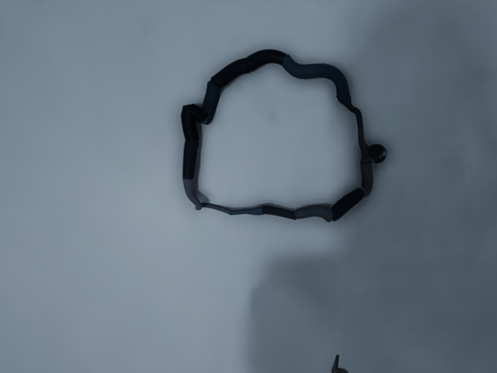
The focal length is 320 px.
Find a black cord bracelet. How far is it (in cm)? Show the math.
Pixel: (192, 110)
Edges: (182, 126), (365, 141)
Size in the image = √((365 - 182)² + (141 - 126)²) = 184 px
Actual size ≈ 7.3 cm
Distance from the camera = focal length · actual size / size in the image = 320 · 7.3 / 184 = 12.7 cm
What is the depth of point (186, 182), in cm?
13.0
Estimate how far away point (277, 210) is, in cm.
13.2
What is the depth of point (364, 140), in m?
0.129
